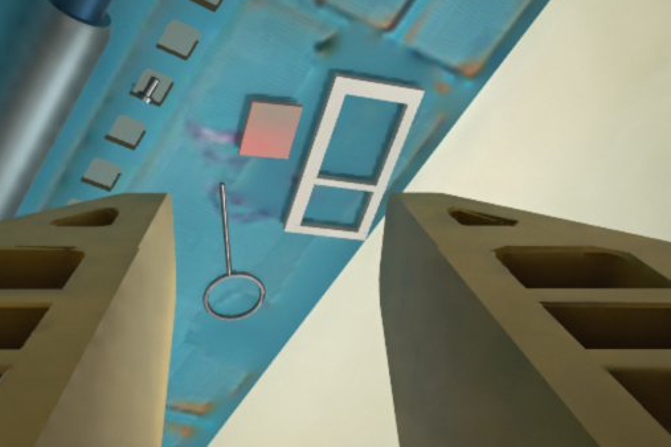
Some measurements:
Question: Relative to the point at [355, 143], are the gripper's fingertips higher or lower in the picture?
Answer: In the picture, the gripper's fingertips appear lower than the point at [355, 143].

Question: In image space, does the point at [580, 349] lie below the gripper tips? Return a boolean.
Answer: True.

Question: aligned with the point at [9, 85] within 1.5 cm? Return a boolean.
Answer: false

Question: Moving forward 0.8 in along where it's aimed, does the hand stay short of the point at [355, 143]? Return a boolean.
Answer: true

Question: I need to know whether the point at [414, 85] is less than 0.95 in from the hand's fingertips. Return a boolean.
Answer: false

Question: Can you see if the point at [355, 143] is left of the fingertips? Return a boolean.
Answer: false

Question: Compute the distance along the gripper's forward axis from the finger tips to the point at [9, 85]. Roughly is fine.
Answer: 3 cm ahead.

